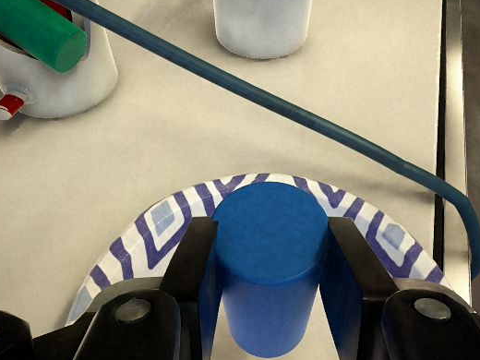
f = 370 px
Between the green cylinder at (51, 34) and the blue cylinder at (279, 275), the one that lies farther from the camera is the green cylinder.
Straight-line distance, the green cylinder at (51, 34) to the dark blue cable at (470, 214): 25.4 centimeters.
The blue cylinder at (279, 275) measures 2.5 centimeters across.
